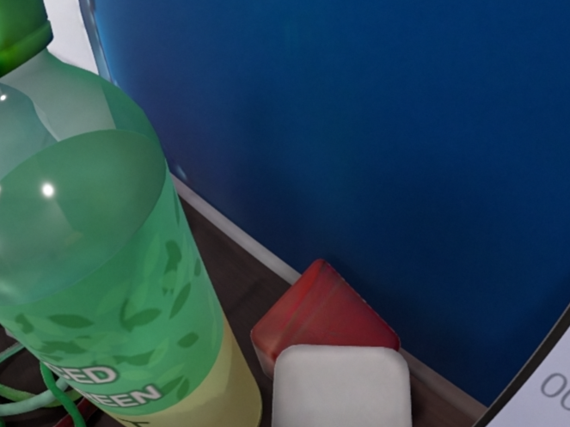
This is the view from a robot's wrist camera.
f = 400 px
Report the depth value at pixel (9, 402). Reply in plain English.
Relative to the camera, pixel (9, 402) sits at a depth of 19.6 cm.
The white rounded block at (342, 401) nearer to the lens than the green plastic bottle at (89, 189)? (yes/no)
No
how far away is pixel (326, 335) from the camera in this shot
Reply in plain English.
The distance between the lens and pixel (326, 335) is 16.4 cm.
